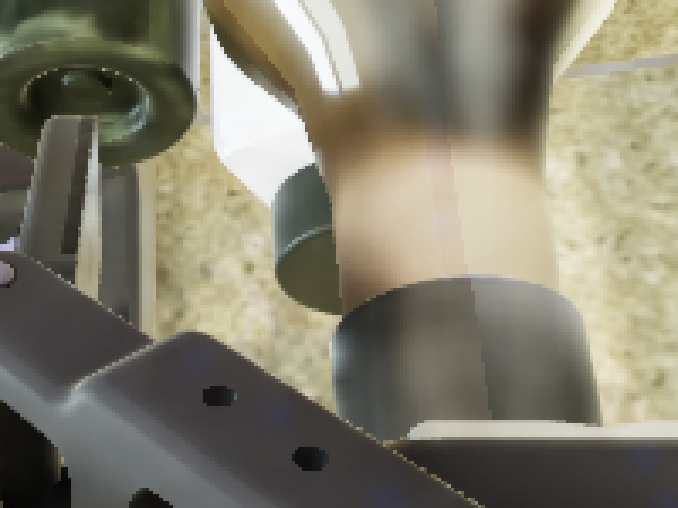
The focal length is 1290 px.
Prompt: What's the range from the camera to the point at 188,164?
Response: 573 mm.

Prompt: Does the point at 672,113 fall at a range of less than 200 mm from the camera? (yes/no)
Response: No.

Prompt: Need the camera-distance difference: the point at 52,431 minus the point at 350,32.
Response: -69 mm.

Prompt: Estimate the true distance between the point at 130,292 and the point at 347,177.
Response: 305 mm.

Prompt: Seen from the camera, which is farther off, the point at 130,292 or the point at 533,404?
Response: The point at 130,292.

